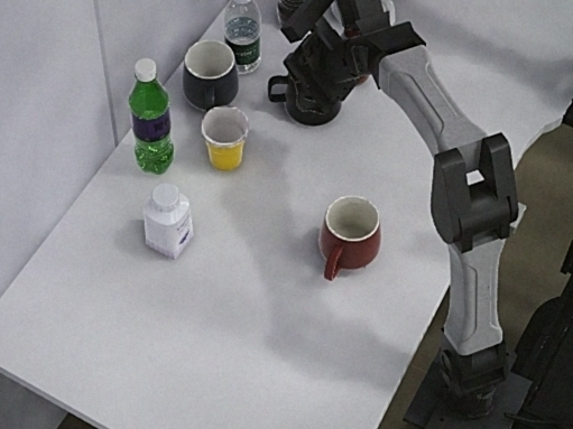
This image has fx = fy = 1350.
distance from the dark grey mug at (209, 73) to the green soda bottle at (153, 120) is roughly 0.3 m
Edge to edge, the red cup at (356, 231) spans 0.1 m.
